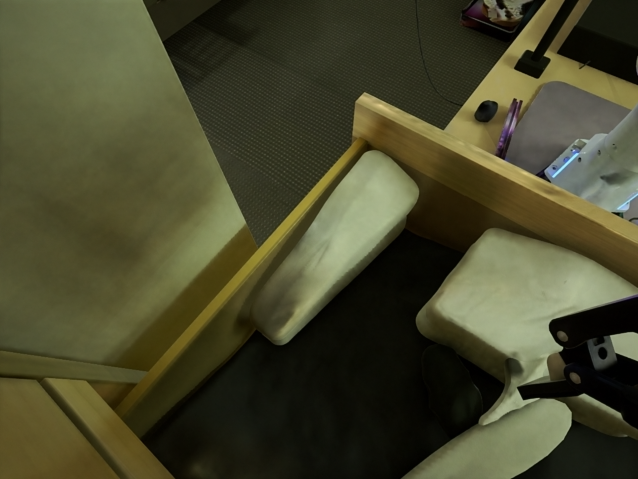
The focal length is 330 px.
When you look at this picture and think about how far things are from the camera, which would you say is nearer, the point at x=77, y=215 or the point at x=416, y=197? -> point at x=77, y=215
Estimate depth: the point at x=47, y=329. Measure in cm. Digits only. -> 22
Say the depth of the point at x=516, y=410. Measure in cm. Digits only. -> 26
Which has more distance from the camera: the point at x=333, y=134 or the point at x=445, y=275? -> point at x=333, y=134
